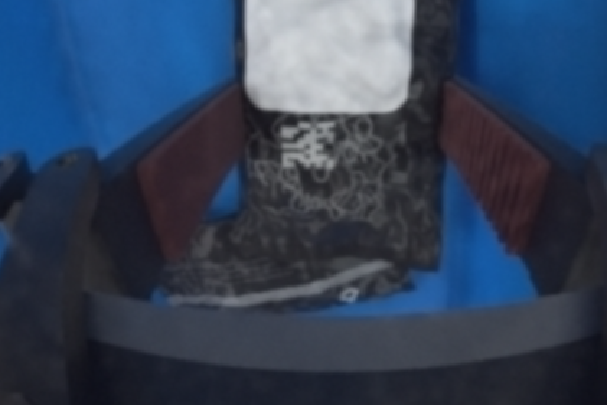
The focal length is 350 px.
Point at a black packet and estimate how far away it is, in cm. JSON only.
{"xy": [303, 38], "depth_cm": 9.3}
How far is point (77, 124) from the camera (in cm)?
12.5
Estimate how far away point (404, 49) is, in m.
0.095
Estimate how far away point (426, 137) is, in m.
0.111
